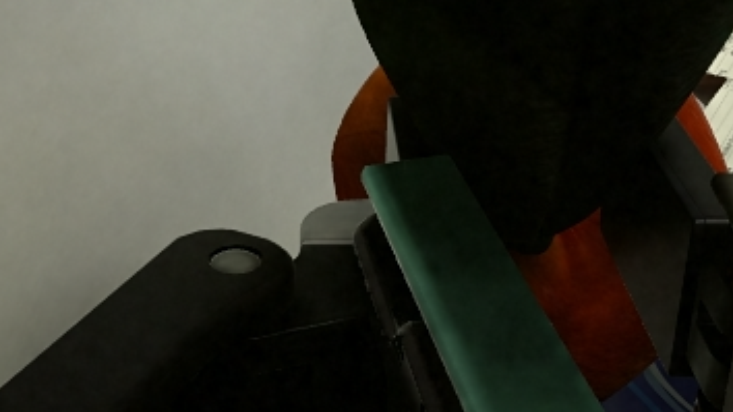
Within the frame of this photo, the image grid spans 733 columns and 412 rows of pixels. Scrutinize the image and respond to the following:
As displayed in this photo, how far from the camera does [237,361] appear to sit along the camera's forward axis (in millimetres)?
117

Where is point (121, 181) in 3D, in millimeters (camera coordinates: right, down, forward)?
(-61, -6, 292)

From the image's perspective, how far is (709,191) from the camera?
0.140m

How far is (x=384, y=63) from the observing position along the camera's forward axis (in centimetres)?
13.4

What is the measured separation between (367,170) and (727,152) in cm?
34.4

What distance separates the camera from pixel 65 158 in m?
0.273

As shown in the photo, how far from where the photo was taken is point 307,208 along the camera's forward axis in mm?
364

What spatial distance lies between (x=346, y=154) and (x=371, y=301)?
12.0cm

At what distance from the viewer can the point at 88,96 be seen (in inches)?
10.68

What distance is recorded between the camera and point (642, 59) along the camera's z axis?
5.22 inches

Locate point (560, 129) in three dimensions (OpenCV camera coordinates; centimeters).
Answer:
(2.3, -0.9, 14.1)

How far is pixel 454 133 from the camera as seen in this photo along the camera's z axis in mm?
141

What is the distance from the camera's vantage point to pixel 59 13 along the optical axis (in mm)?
255

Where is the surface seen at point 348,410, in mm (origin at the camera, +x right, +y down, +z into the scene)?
(-2, 21, 125)
